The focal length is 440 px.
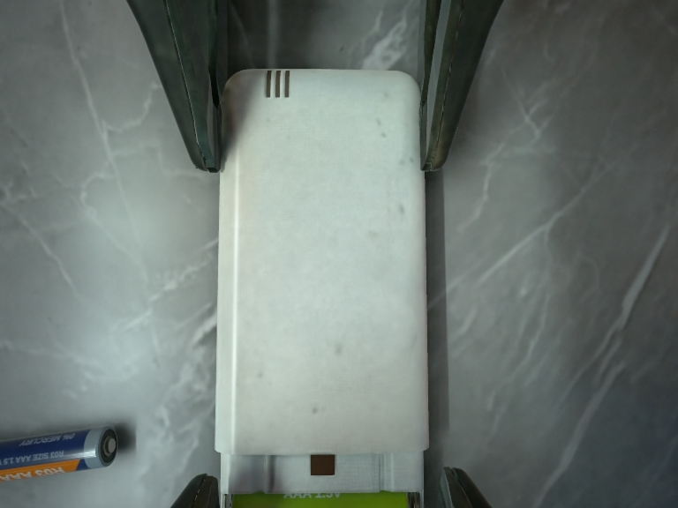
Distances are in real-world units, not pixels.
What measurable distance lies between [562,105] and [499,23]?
0.100ft

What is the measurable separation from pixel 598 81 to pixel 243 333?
122 millimetres

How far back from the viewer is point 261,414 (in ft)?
0.344

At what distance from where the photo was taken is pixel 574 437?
0.122 m

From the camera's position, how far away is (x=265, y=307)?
4.20 inches

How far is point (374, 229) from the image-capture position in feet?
0.357

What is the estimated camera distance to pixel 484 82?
0.422ft

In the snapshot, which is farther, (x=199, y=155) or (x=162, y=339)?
(x=162, y=339)

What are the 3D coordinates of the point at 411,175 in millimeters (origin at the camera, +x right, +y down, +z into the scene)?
(18, -20, 111)

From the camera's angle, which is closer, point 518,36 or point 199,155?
point 199,155

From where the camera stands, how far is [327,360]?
4.17 inches

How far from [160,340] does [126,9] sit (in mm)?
98

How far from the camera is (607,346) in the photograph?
0.124 meters

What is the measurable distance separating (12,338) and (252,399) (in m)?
0.075

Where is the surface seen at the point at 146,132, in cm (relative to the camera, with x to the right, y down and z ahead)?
(-5.6, -3.5, 12.8)

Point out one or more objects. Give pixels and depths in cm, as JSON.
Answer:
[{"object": "blue orange battery", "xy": [17, 465], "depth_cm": 11.2}, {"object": "white remote control", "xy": [283, 318], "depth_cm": 10.7}]

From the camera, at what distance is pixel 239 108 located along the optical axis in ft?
0.363

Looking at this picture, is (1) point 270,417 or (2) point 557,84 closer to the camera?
(1) point 270,417
